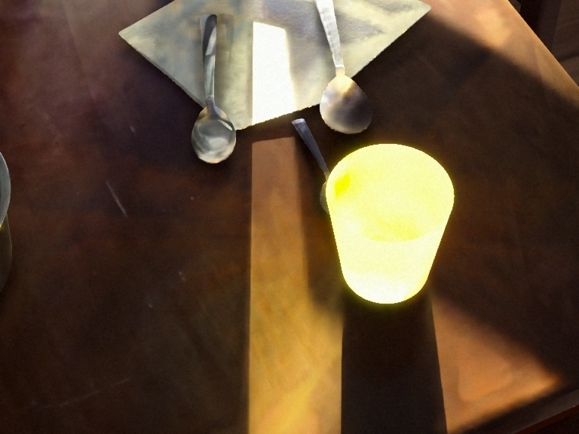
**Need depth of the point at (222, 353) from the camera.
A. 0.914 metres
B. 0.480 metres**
A

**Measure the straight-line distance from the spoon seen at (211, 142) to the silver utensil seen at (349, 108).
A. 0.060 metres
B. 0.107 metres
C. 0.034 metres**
B

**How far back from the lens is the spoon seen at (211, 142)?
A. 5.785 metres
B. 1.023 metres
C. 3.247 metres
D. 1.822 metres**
B

